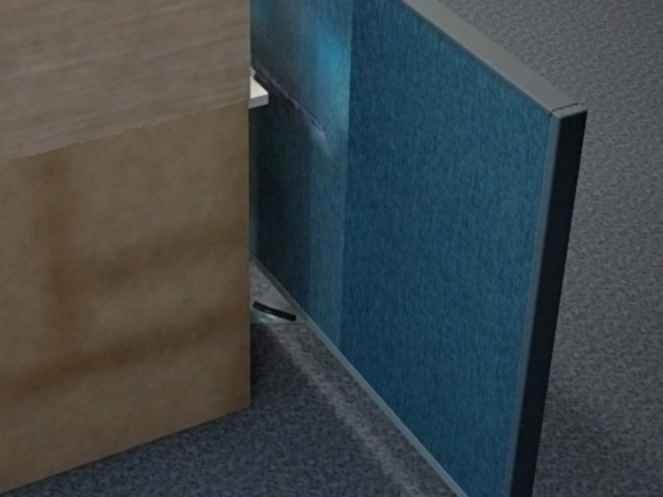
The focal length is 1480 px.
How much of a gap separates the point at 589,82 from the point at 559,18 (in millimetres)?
344

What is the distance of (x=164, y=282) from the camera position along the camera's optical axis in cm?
238.3

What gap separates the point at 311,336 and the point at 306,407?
0.200m

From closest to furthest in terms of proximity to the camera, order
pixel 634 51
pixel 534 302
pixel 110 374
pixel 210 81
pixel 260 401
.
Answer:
pixel 534 302 < pixel 210 81 < pixel 110 374 < pixel 260 401 < pixel 634 51

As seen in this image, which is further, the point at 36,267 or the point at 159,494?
the point at 159,494

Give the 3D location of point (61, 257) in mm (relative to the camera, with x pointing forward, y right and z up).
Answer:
(2252, -411, -14)

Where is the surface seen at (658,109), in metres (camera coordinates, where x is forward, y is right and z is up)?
(3.537, 0.778, 0.331)

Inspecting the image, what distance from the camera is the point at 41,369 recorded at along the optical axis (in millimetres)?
2349

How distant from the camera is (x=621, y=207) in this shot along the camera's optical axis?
318.9cm

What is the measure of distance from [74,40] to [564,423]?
1.122 meters

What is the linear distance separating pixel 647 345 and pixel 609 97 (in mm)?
946

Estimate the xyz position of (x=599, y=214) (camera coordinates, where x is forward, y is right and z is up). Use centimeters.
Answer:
(316.5, 57.0, 7.3)

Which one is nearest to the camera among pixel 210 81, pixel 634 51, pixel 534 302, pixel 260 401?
pixel 534 302

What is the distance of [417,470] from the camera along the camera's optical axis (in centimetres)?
251.7

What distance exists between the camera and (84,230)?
224.7 centimetres

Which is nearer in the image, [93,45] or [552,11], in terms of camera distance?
[93,45]

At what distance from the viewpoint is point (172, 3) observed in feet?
6.937

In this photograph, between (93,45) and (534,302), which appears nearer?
(534,302)

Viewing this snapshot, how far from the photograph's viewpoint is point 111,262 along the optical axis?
2306 millimetres

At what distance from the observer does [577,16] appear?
12.881ft

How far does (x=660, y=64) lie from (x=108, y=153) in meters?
1.937

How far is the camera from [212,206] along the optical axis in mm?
2349

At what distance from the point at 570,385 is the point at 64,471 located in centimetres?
91.8
